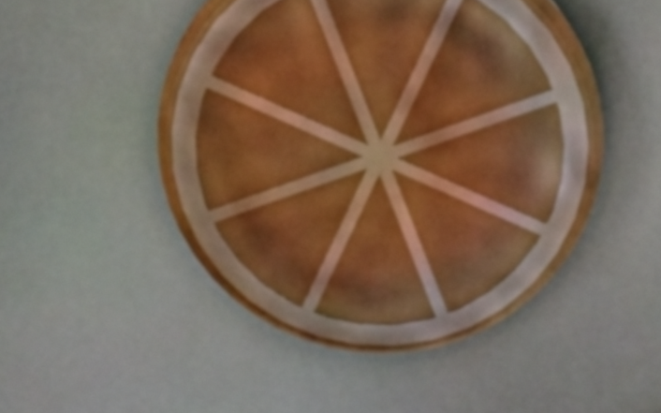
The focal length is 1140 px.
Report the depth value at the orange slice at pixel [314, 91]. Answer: Around 14.0 cm.
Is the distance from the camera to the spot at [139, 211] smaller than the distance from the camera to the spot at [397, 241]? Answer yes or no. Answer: no
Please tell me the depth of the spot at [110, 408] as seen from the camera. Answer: It's about 17.9 cm away.
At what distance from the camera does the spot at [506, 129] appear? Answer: Maybe 13.9 cm.
